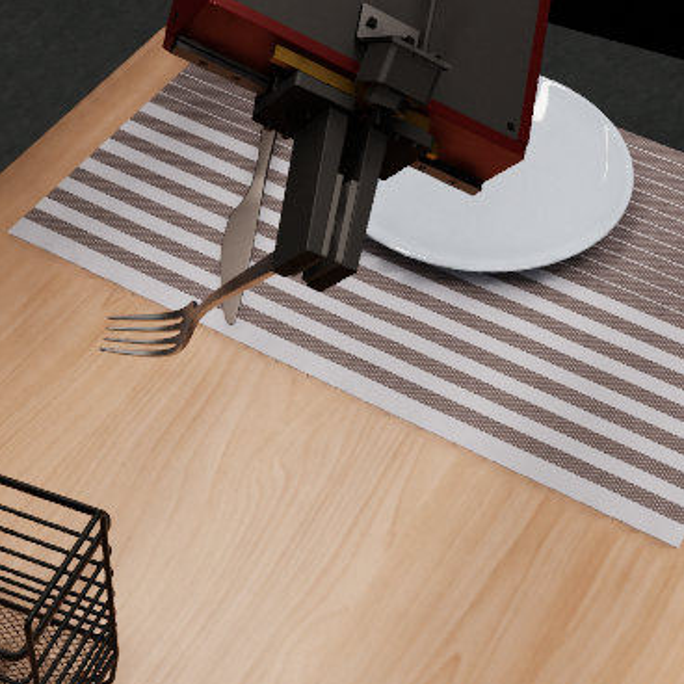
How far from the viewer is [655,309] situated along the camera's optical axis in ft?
3.255

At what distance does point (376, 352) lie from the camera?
959 millimetres

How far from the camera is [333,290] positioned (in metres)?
0.992

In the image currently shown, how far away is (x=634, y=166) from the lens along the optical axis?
1081 millimetres

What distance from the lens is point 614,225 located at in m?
1.013

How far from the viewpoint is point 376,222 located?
1.016 meters

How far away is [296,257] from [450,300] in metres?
0.375

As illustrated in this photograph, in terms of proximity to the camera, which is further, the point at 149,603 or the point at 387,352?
the point at 387,352

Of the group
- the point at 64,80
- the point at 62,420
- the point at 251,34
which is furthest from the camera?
the point at 64,80

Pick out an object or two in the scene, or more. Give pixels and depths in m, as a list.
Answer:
- fork (197, 311): 0.730 m
- table knife (233, 240): 1.014 m

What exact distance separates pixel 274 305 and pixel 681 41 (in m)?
1.372

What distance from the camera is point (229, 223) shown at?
3.358 feet

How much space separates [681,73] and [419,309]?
1327mm

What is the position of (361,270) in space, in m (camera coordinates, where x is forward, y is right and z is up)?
(1.005, 0.012, 0.044)

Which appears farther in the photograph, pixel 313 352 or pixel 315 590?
pixel 313 352

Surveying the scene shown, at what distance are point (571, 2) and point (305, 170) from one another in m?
1.666

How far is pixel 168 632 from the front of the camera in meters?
0.827

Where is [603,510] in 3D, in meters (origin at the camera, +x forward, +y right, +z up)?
(0.887, 0.142, -0.091)
